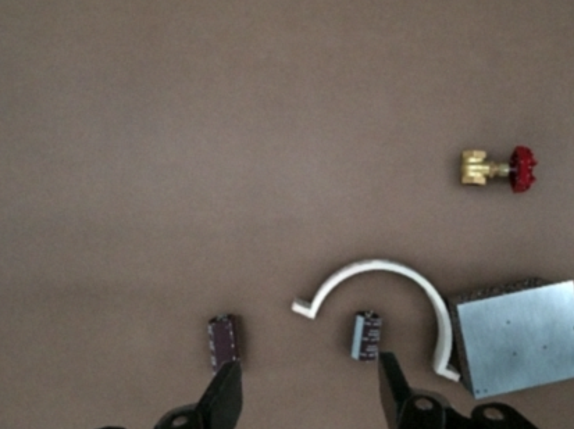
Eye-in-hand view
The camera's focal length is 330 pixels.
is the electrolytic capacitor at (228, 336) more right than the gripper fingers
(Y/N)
N.
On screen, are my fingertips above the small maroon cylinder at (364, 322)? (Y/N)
N.
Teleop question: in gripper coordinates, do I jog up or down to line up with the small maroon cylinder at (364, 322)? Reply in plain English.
Move the gripper down.
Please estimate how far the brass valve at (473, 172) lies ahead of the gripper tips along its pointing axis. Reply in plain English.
220 millimetres.
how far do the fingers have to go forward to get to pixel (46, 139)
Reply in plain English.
Roughly 237 millimetres ahead of the tips.
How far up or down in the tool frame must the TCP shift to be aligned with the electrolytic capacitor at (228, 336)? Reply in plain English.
Move the gripper 67 millimetres down.
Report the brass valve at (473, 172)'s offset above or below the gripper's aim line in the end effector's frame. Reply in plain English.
The gripper should go 111 millimetres up.
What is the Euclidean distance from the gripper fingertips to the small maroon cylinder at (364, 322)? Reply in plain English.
That's about 218 millimetres.
